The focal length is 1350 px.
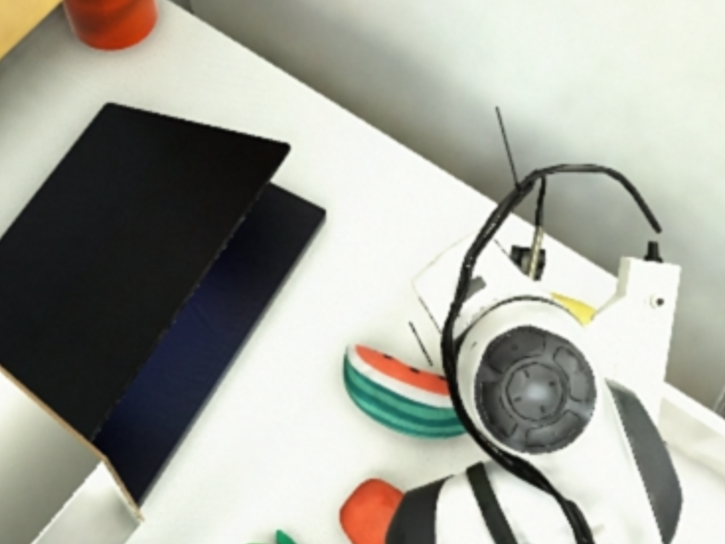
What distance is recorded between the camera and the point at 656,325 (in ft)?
3.020

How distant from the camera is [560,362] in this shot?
75.1 centimetres

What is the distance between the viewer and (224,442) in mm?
1125

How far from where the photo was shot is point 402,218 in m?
1.210

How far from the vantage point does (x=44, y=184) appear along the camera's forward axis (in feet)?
3.964

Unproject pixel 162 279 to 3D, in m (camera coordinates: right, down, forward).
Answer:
(-0.157, 0.006, 1.084)

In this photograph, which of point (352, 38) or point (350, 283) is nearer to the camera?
point (350, 283)

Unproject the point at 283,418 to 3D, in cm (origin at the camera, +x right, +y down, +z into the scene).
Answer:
(-6.5, 12.1, 113.2)

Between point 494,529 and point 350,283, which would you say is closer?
point 494,529

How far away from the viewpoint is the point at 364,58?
1322mm

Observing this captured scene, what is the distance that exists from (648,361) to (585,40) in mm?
284

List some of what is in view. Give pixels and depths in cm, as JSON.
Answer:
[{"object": "toy watermelon", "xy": [417, 390], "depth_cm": 108.2}]

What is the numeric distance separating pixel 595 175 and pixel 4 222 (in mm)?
528

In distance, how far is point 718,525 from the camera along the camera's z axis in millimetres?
1244

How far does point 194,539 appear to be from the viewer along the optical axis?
3.580 feet

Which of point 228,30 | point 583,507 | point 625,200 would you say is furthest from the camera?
point 228,30

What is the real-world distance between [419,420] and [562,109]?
301 mm

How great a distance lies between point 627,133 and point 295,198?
297 mm
